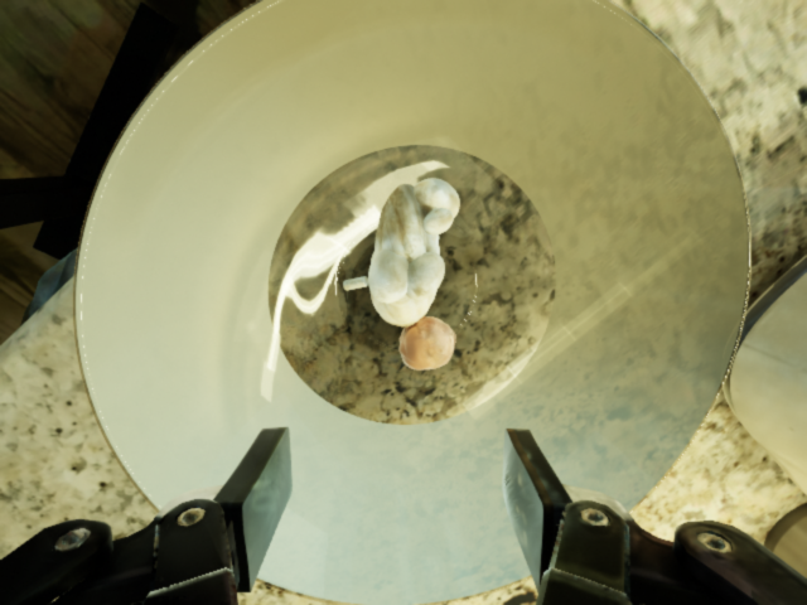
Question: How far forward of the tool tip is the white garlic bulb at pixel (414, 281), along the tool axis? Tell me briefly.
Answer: 10.2 centimetres ahead.

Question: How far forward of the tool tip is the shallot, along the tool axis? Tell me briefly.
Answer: 11.9 centimetres ahead.

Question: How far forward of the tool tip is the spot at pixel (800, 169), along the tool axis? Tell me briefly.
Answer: 18.1 centimetres ahead.

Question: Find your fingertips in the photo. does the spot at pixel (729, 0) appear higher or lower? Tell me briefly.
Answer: In the photo, the spot at pixel (729, 0) appears higher than the fingertips.

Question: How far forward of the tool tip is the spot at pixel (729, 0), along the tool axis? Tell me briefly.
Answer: 15.7 centimetres ahead.

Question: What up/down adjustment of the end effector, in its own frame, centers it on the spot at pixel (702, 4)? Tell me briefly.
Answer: You'd move 20.0 centimetres up.

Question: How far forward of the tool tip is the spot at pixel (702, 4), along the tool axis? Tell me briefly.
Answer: 15.5 centimetres ahead.

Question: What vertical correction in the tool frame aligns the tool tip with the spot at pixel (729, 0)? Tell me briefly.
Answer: You'd move 20.3 centimetres up.

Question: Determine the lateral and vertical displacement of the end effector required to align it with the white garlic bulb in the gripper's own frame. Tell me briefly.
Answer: 0.8 centimetres right and 4.1 centimetres up.

